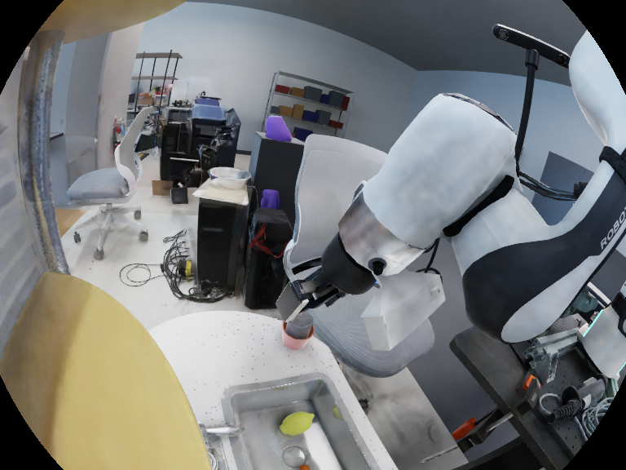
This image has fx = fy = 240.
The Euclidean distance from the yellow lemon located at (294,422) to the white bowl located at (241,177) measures 113.9 centimeters.
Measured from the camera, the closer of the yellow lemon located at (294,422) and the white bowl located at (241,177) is the yellow lemon.
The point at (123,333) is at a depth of 9.4 centimeters.
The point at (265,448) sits 26.1 centimeters from the camera.
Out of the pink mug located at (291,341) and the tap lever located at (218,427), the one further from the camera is the pink mug.
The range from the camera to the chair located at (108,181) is 101.4 centimeters.
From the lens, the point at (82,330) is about 8.1 centimeters away.
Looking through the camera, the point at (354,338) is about 58.3 centimeters away.
